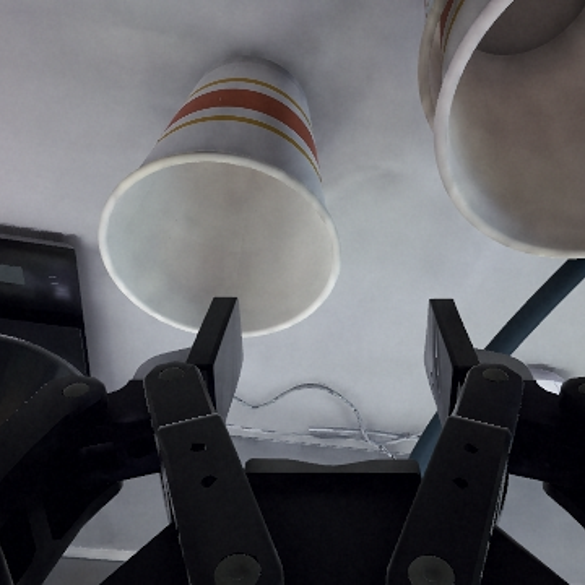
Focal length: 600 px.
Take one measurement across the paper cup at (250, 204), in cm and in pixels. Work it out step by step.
True span: about 10.4 cm
Opposite edges: (160, 320), (311, 127)
Apparent span = sqrt((311 - 160)^2 + (320 - 127)^2) = 245 px
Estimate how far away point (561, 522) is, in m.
0.502
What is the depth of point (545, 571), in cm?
8.7
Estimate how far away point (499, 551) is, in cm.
9.1
